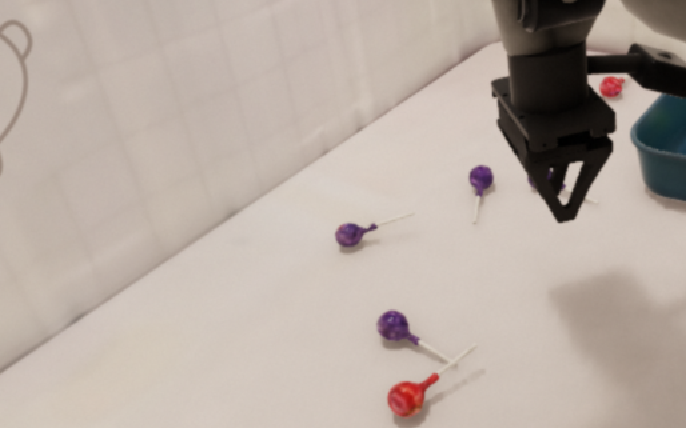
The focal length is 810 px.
Q1. What depth would a depth sensor at the camera report for pixel <685, 146>, in cm? Tell me briefly.
A1. Depth: 84.0 centimeters.

Q2. How far are pixel <685, 146> and the red lollipop at <405, 399> from each other, in cm? Tell me briefly.
A2. Looks like 45.0 centimeters.

Q3. I'd like to know which is nearer the camera: pixel <362, 231> or the red lollipop at <405, 399>. Answer in a sentence.
A3. The red lollipop at <405, 399> is closer to the camera.

